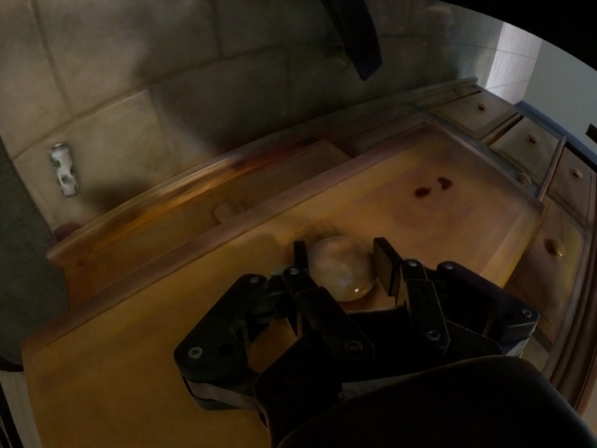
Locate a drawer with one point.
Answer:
(533, 160)

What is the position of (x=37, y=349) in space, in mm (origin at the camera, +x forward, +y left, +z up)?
(128, 208, -100)

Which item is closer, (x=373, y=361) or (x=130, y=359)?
(x=373, y=361)

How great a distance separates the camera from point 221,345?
0.256 feet

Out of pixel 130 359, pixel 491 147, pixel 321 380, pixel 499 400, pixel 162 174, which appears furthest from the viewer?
pixel 491 147

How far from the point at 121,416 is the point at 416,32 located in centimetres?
108.4

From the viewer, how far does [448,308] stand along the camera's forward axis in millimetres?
121

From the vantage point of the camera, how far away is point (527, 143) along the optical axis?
0.66 metres

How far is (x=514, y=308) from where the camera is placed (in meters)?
0.08

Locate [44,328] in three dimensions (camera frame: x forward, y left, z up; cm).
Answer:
(14.4, 21.1, -8.6)

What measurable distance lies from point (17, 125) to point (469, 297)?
2.049ft

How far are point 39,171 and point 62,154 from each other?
83 mm

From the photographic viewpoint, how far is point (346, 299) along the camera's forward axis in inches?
5.91

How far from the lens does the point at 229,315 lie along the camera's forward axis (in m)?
0.09

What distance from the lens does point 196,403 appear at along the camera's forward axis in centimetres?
7.8

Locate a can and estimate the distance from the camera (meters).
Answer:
(70,191), 0.388 meters

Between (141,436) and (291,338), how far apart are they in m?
0.11

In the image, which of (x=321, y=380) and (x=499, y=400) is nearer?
(x=499, y=400)

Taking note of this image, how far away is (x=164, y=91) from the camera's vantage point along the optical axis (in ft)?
1.42
